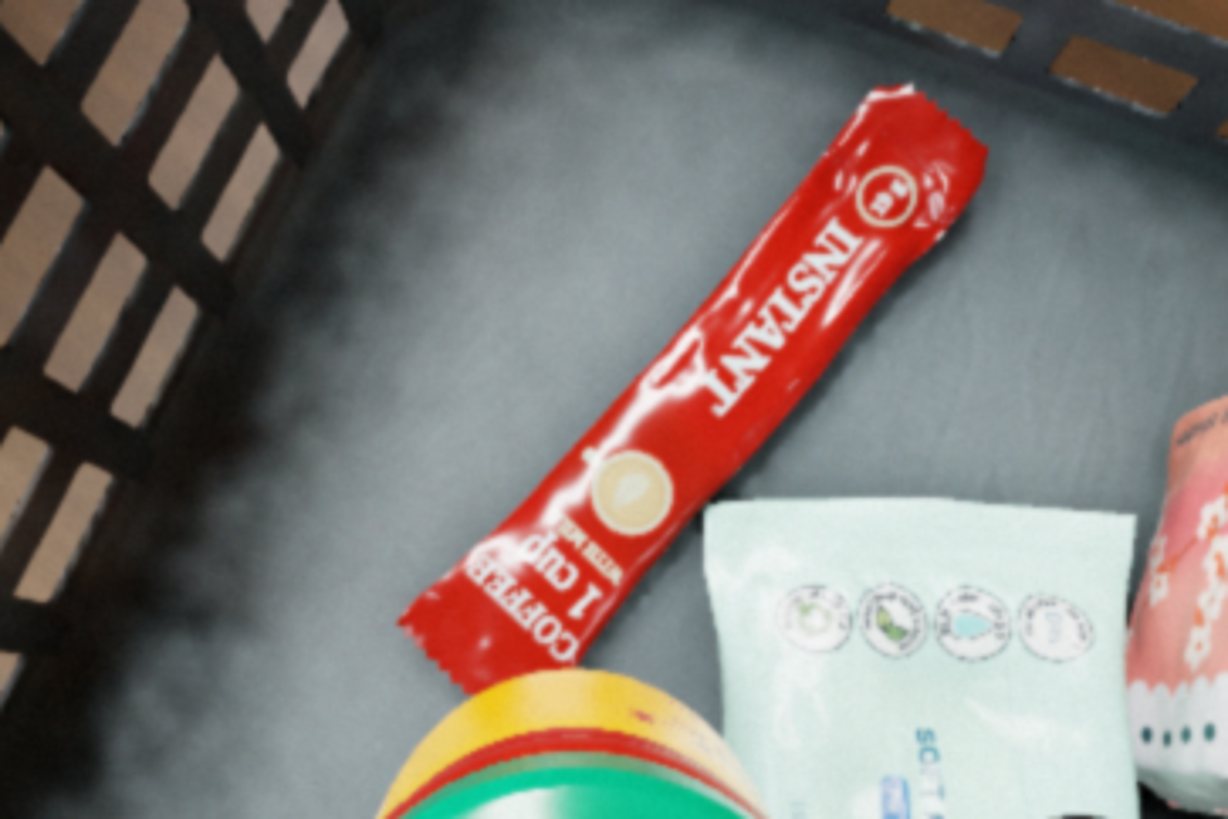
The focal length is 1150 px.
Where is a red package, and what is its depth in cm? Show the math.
Pixel: (580, 516)
Edges: (450, 683), (956, 118)
Size in pixels = √((956 − 450)² + (683 − 118)²) = 758 px
True size ≈ 15.4 cm
Distance from the camera = focal length × true size / size in pixels = 1150 × 15.4 / 758 = 23.4 cm
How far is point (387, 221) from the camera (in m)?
0.252
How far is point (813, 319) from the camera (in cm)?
23.4
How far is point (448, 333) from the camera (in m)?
0.246
